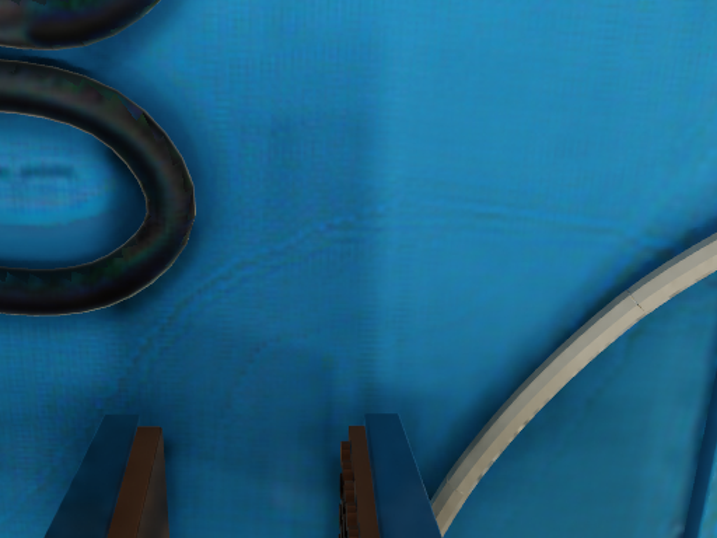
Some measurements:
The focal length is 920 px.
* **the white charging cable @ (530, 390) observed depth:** 12 centimeters.
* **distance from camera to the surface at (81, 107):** 10 centimeters.
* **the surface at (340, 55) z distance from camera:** 11 centimeters.
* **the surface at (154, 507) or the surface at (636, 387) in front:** The surface at (154, 507).
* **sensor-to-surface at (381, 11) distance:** 11 centimeters.
